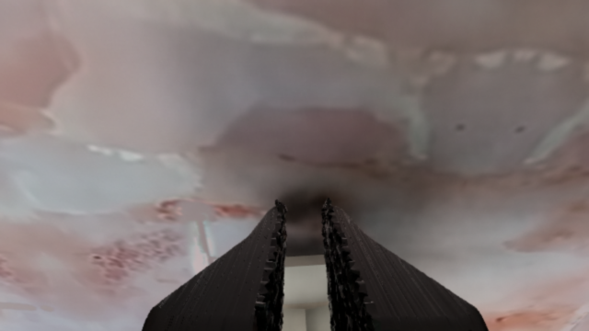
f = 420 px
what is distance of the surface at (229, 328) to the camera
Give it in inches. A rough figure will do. 3 inches
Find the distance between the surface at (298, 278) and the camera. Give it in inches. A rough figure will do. 7 inches
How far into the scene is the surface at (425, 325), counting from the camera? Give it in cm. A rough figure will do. 7 centimeters
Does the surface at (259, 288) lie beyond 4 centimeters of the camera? yes
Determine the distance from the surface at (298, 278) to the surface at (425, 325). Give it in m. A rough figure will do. 0.11 meters
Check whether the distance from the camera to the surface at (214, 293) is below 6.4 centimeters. no
